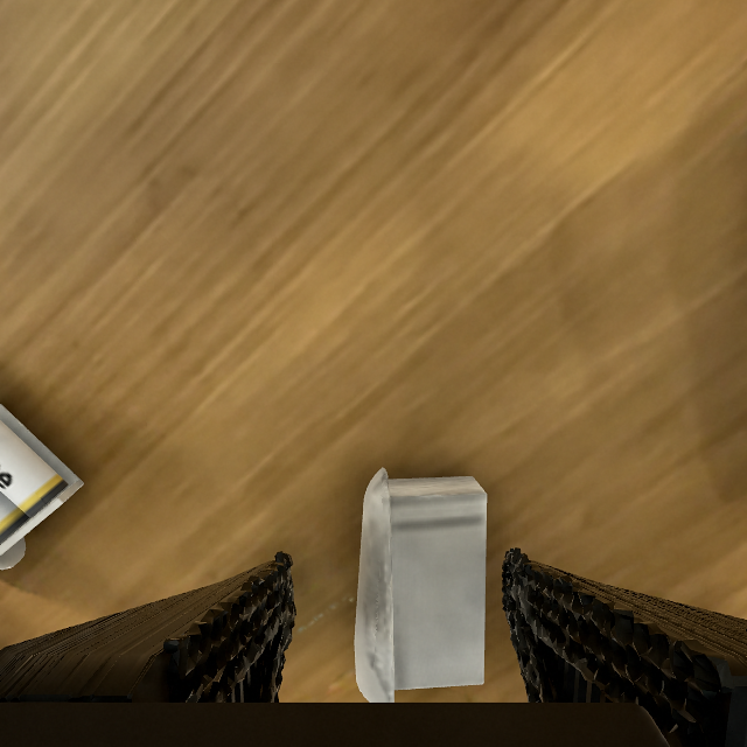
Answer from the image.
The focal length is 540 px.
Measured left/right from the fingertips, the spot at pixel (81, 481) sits 8.5 cm to the left.
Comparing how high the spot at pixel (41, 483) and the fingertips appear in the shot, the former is higher.
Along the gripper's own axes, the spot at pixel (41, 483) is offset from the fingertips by 8.9 cm to the left, 2.3 cm up and 0.5 cm forward.
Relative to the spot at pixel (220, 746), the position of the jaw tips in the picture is higher.
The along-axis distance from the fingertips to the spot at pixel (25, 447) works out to 0.9 cm.
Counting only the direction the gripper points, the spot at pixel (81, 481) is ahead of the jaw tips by 1.6 cm.
